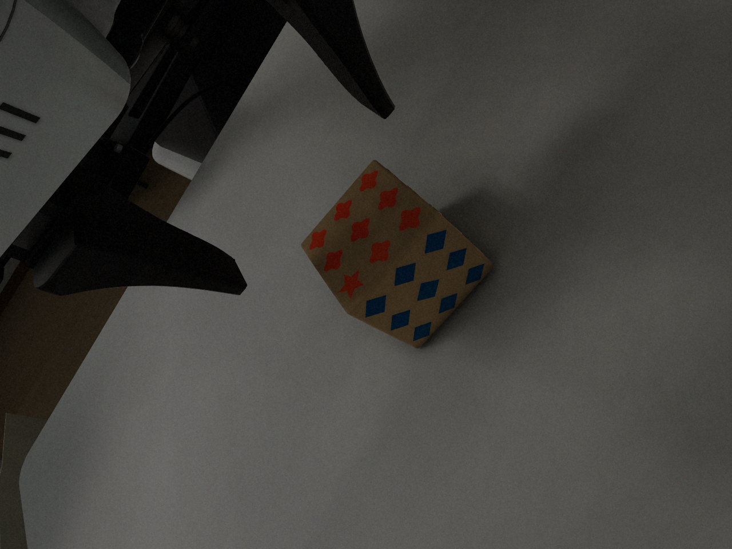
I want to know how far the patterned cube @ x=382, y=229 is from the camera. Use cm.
19.4
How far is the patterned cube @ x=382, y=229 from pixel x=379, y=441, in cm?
10.4
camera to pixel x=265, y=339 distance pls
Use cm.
30.4
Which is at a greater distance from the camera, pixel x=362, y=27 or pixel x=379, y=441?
pixel x=362, y=27
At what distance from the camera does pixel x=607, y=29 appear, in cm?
23.3
